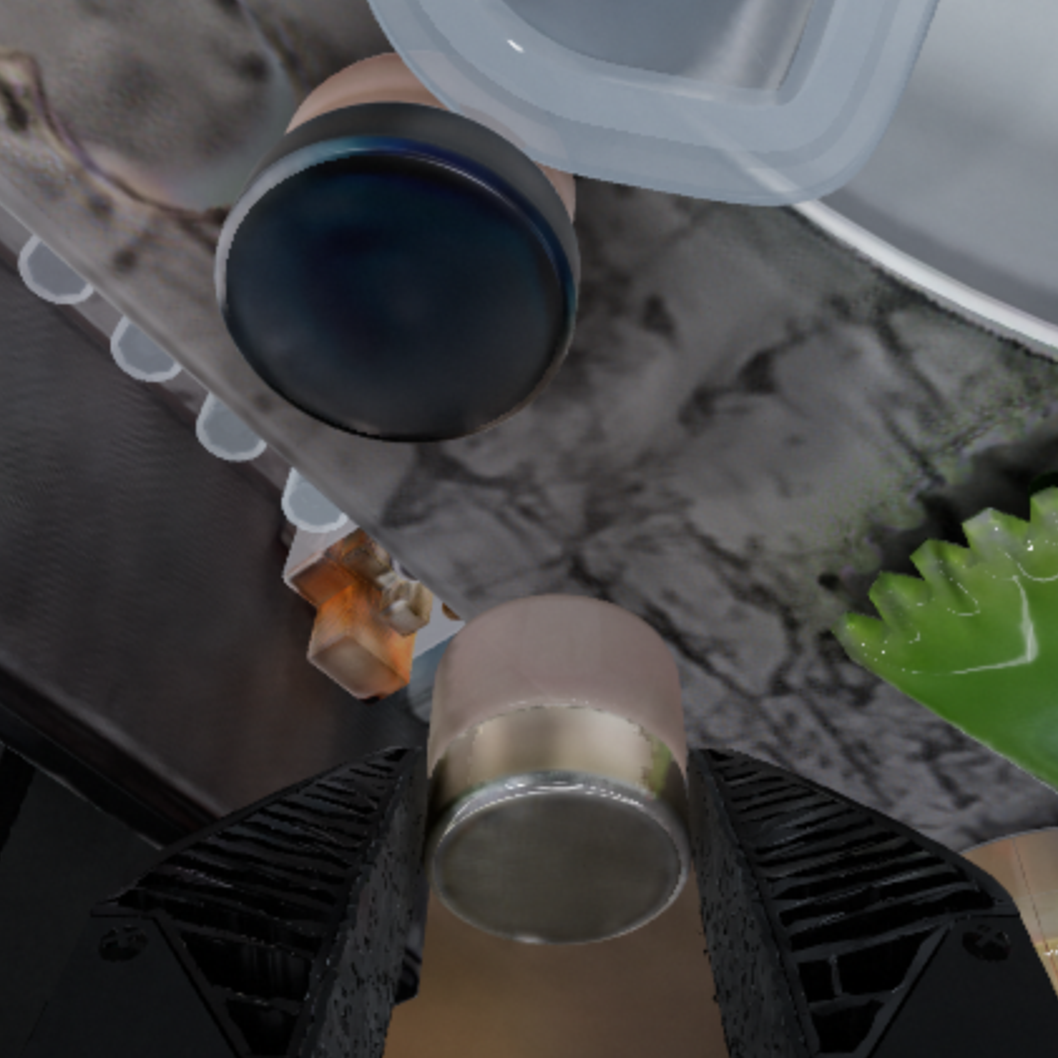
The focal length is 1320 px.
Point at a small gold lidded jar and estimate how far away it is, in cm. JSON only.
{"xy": [586, 667], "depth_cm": 17.3}
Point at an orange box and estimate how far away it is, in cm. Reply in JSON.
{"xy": [378, 657], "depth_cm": 64.6}
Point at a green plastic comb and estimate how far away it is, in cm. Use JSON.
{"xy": [1039, 629], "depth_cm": 21.9}
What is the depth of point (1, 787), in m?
0.656
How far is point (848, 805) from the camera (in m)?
0.155
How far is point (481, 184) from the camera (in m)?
0.157
